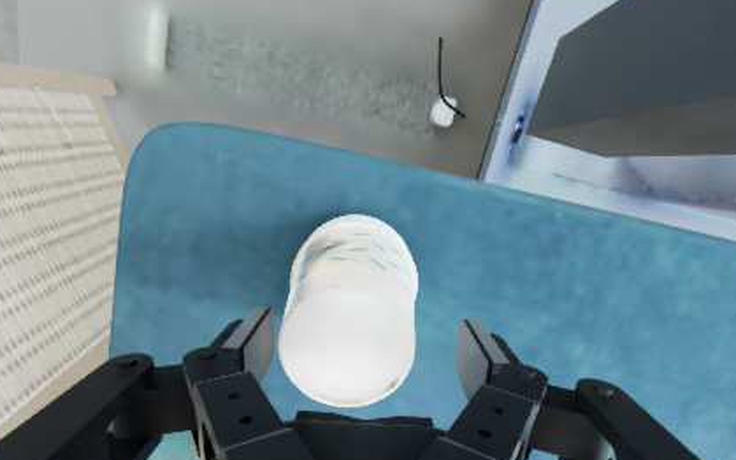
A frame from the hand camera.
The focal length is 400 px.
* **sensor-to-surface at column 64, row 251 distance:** 66.1 centimeters.
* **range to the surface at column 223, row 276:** 25.7 centimeters.
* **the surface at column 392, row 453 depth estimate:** 7.1 centimeters.
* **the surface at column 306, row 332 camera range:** 14.7 centimeters.
